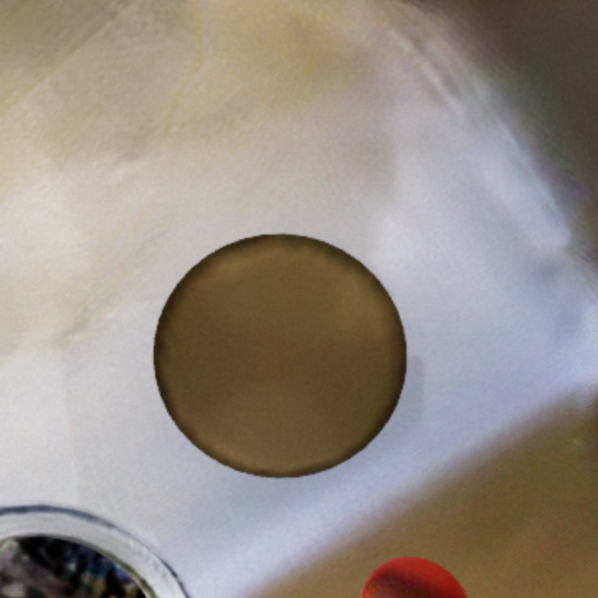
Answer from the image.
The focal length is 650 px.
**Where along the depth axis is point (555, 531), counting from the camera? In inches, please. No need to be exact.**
About 9 in from the camera.

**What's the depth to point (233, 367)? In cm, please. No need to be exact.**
20 cm, roughly.

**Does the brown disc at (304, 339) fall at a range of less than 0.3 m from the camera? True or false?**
true

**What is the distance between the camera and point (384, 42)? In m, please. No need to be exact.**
It's 0.19 m away.

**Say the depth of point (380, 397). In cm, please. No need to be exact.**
Maybe 21 cm.

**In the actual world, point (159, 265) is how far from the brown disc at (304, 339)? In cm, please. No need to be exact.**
Around 5 cm.

